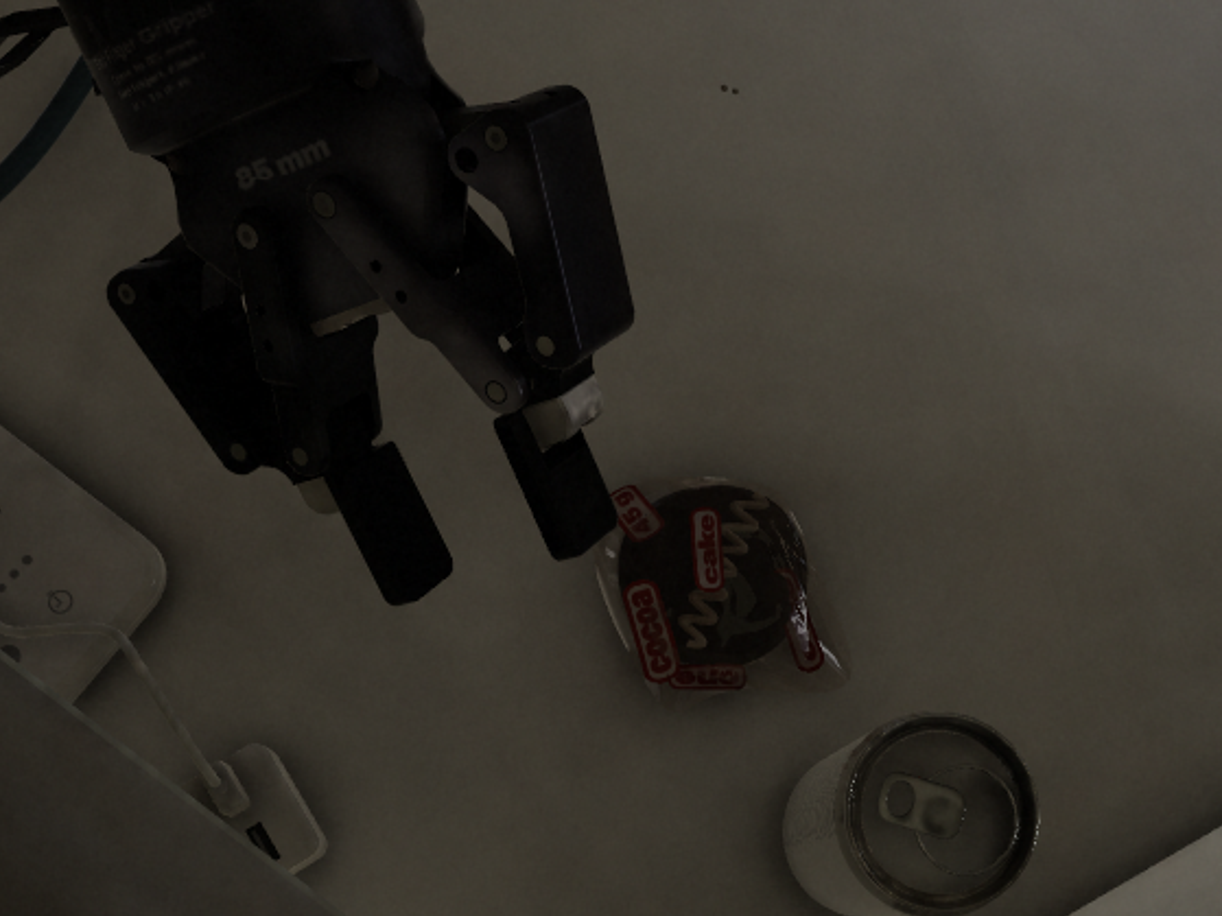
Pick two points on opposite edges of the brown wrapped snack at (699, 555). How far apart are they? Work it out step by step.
Actual size ~ 7.7 cm
Edges: (668, 476), (753, 688)
Size in the image = sqrt((753 - 668)**2 + (688 - 476)**2) = 228 px
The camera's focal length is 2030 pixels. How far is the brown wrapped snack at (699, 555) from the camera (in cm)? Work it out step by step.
Depth = focal length * actual size / size in the image = 2030 * 7.7 / 228 = 68.6 cm
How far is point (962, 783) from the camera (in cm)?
56.1
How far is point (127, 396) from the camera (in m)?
0.713
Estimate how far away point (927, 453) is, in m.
0.741
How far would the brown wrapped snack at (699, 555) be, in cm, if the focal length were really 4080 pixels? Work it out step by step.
Depth = focal length * actual size / size in the image = 4080 * 7.7 / 228 = 137.8 cm
